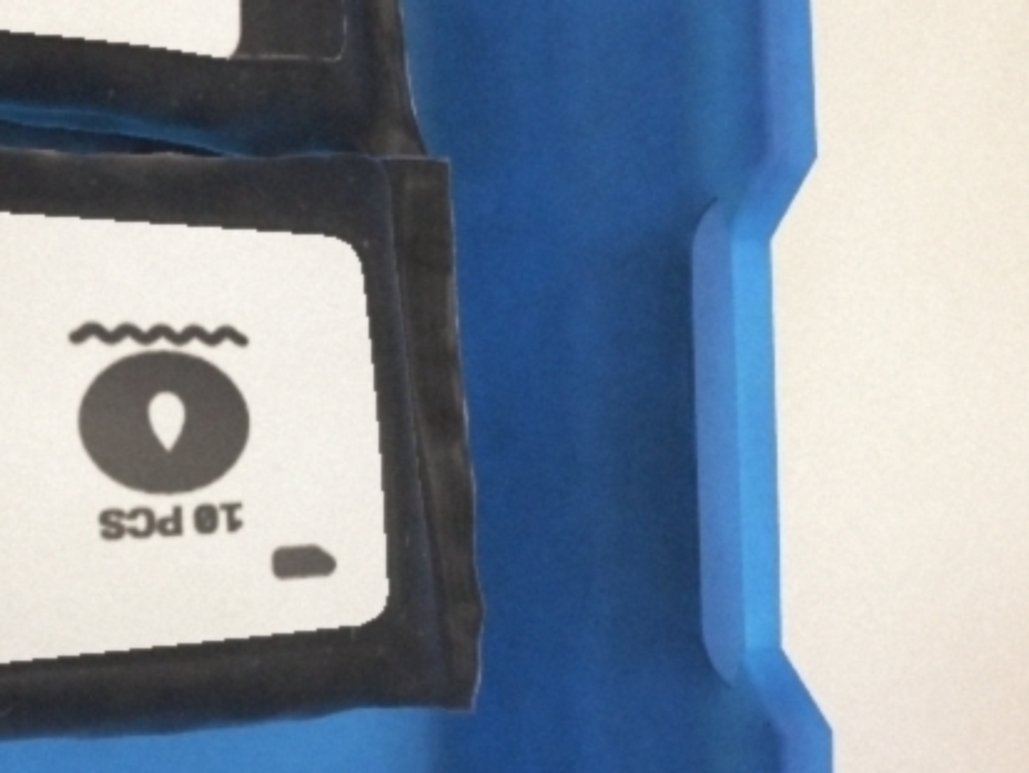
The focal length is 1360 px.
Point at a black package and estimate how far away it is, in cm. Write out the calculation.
Position in the image: (275, 407)
Endpoints: (127, 154), (127, 737)
Span in the image = 737 - 154 = 583 px
Real span: about 7.7 cm
Depth = focal length * real span / span in the image = 1360 * 7.7 / 583 = 18.0 cm
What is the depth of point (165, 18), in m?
0.208
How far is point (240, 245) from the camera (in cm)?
18.4
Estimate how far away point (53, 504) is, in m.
0.165
